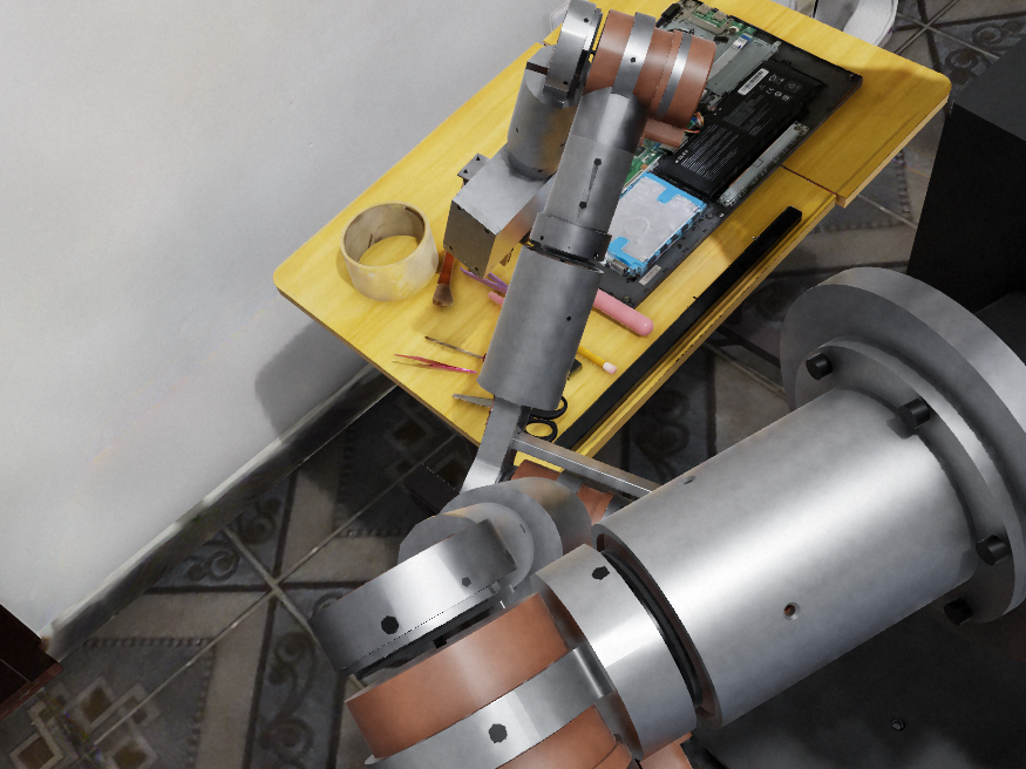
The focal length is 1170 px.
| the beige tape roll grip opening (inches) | 3 |
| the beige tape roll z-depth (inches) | 47 |
